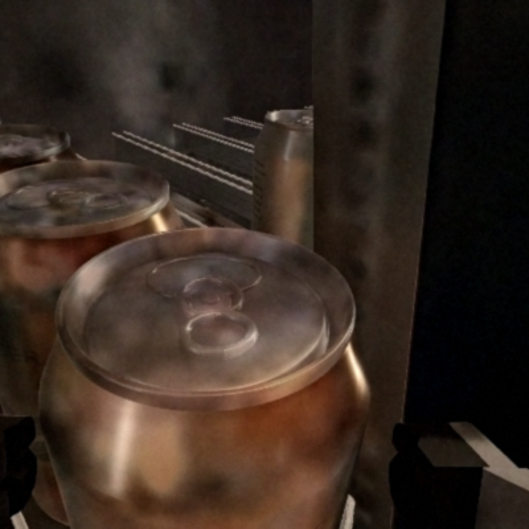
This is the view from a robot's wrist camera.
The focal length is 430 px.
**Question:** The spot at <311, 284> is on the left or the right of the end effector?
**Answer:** Right.

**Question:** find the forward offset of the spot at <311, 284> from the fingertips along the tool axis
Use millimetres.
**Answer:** 10 mm.

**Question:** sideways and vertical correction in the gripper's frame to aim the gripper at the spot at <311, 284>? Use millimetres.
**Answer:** Right 21 mm; up 32 mm.

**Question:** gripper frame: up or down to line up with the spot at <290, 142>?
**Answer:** Up.

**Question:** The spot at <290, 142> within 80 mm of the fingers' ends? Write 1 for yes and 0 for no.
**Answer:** 0

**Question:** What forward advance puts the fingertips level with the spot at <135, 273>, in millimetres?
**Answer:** 10 mm.

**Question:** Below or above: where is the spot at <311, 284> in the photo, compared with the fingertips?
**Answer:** Above.

